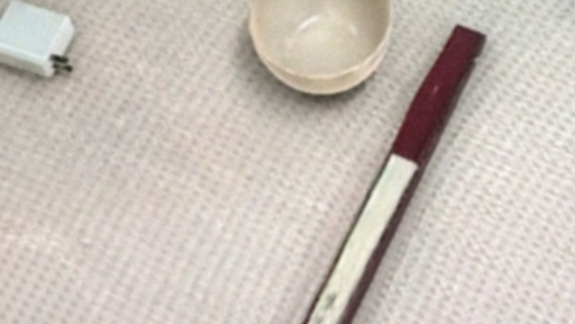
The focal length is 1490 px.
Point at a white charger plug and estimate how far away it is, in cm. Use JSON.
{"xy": [36, 44], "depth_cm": 121.5}
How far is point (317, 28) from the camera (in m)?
1.247
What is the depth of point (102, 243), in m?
1.169
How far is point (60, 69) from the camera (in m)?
1.227
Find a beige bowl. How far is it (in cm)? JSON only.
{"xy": [339, 19], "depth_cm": 124.8}
